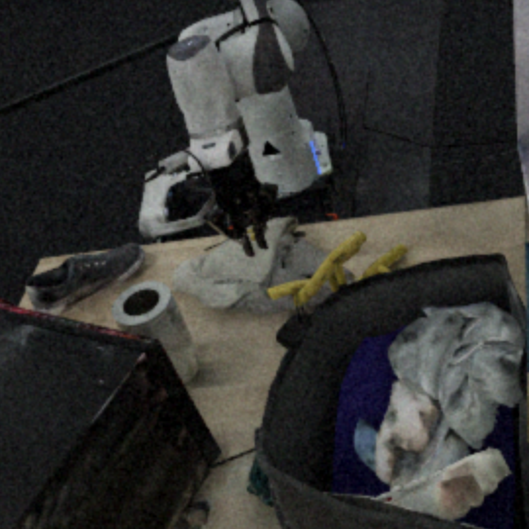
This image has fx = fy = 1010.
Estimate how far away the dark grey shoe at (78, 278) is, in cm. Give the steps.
True span: about 23.2 cm
Endpoints: (31, 301), (142, 248)
Apparent span = sqrt((142 - 31)^2 + (301 - 248)^2) = 123 px
Depth = focal length * true span / apparent span = 1010 * 23.2 / 123 = 190.5 cm
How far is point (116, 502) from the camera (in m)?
1.326
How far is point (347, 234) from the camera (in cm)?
183.8
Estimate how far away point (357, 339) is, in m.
1.314
